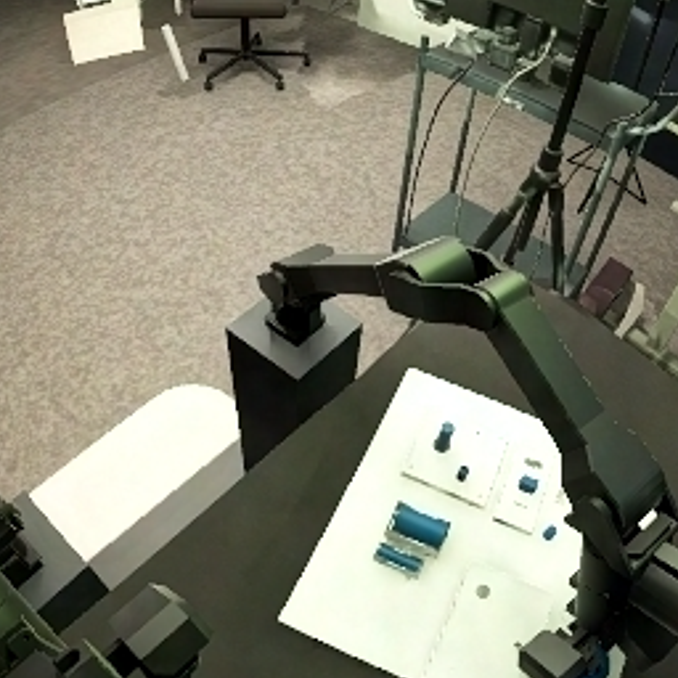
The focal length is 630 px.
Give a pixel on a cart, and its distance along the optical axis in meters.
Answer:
(440, 213), 2.173 meters

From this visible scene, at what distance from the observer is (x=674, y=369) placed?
201.1 centimetres

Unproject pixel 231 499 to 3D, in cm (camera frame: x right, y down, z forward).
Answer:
(-12.6, 18.7, 71.1)

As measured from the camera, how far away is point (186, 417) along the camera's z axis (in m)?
1.45

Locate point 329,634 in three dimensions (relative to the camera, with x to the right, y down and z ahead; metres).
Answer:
(-0.007, 0.309, 0.608)

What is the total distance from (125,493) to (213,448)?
226 millimetres

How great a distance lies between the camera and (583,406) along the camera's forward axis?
1.516 feet

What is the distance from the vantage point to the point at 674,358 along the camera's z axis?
80.07 inches

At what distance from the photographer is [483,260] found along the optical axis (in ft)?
1.81

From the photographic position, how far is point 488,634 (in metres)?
0.60

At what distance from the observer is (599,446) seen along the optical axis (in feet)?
1.47

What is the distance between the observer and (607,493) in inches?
16.88

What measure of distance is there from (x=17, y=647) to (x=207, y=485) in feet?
3.68

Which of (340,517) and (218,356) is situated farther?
(218,356)

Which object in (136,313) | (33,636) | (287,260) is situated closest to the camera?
(33,636)

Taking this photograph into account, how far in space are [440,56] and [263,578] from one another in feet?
4.69

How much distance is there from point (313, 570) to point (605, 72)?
1.41m

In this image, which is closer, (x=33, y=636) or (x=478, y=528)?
(x=33, y=636)
